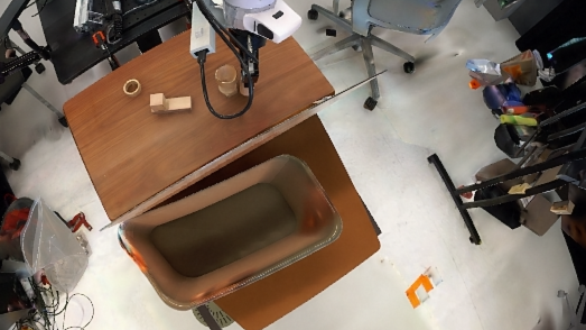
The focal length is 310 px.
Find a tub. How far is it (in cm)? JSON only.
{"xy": [224, 251], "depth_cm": 75.9}
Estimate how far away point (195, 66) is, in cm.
69.6
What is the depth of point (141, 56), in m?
0.698
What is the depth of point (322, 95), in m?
0.693
